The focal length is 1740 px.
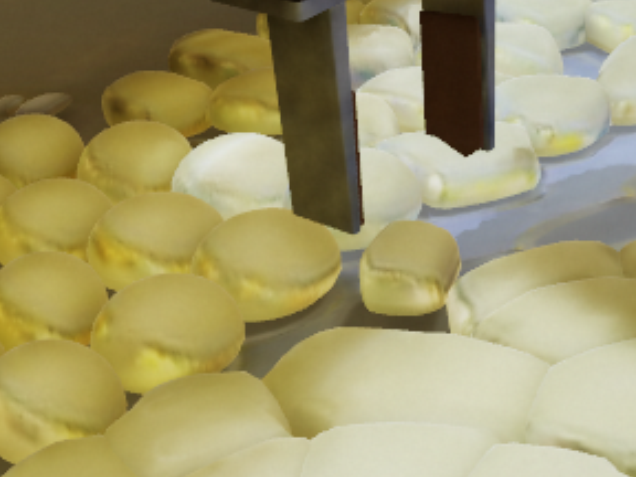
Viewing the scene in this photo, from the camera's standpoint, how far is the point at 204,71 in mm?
828

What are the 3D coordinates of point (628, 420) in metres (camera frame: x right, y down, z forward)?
(0.080, 0.047, 0.454)

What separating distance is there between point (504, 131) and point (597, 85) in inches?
2.23

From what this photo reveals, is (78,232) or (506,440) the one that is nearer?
(506,440)

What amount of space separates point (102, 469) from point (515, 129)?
269 millimetres

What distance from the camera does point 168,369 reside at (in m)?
0.552

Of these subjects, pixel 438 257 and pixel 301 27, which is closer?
pixel 301 27

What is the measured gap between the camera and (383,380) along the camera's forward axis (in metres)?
0.492

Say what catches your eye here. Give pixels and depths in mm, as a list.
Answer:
- small dough chunk [422, 272]: 579 mm

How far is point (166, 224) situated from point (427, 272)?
0.339 ft

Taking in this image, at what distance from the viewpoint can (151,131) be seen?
711mm

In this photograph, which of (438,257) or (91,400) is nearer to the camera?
(91,400)

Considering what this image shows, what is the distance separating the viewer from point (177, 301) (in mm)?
559

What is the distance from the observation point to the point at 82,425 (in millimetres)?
523

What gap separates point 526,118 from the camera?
2.266 feet

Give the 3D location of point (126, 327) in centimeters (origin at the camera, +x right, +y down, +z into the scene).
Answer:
(-6.1, 2.9, 55.6)

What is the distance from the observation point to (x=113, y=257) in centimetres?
62.6

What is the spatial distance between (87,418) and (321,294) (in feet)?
0.365
